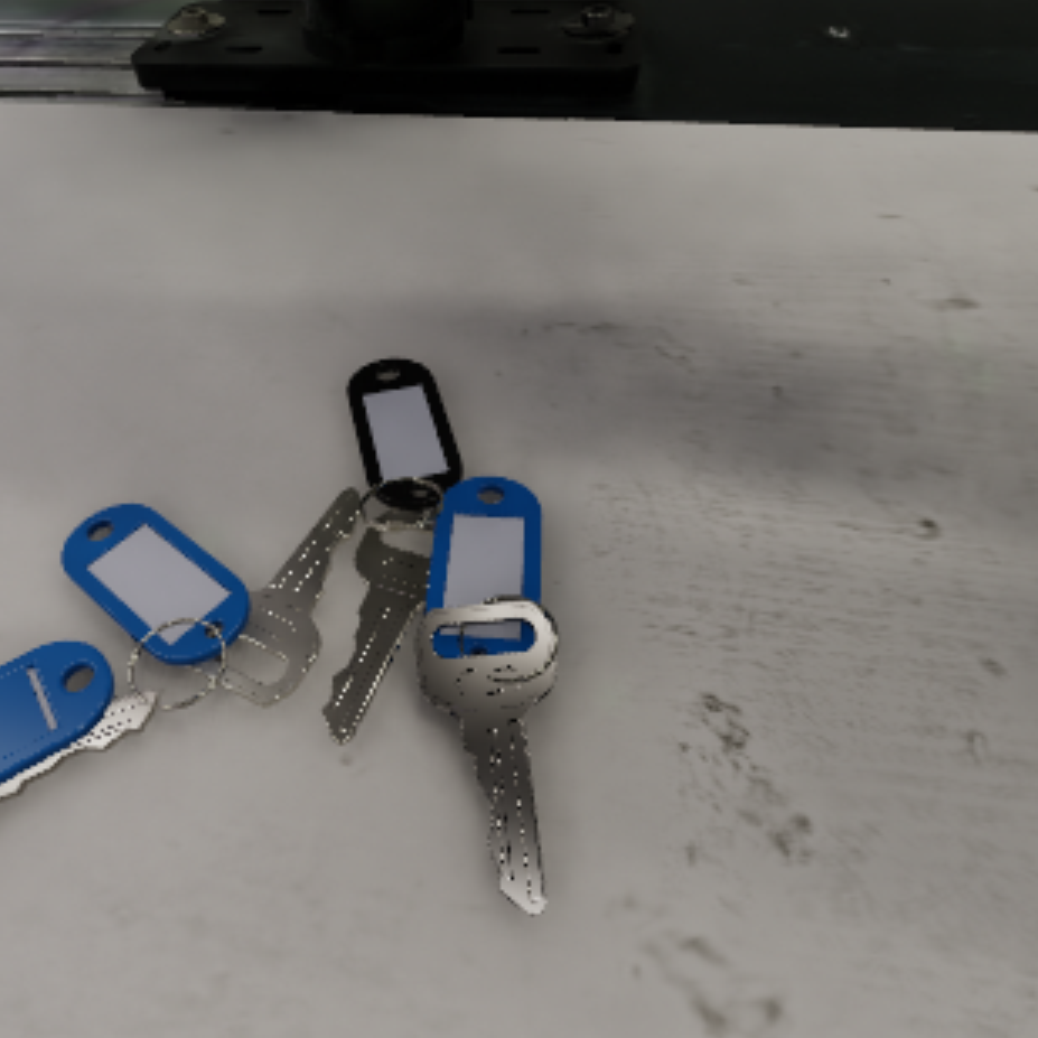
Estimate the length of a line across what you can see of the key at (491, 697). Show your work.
Physical span: about 2.0 cm
Edge pixels: (427, 697), (543, 697)
Span in pixels = 543 - 427 = 116 px
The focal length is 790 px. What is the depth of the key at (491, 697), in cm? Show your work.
Distance from the camera = focal length * physical span / span in pixels = 790 * 2.0 / 116 = 13.6 cm
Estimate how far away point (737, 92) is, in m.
0.295
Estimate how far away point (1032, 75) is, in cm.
29.2
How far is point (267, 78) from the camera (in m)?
0.309
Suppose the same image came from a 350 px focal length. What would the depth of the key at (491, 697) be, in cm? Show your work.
Distance from the camera = focal length * physical span / span in pixels = 350 * 2.0 / 116 = 6.0 cm
